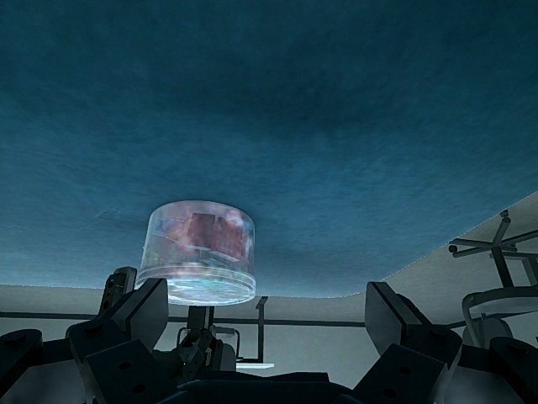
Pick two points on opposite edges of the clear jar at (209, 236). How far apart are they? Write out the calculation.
Real size ~ 9.1 cm
Endpoints: (147, 233), (254, 239)
Size in the image = sqrt((254 - 147)**2 + (239 - 233)**2) = 107 px
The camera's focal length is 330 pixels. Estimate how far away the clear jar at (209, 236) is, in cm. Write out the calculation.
Depth = focal length * real size / size in the image = 330 * 9.1 / 107 = 28.1 cm
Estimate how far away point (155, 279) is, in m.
0.134
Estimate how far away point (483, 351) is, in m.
0.096
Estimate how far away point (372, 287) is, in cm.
13.2
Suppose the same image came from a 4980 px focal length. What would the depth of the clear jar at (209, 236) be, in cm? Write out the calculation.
Depth = focal length * real size / size in the image = 4980 * 9.1 / 107 = 423.5 cm
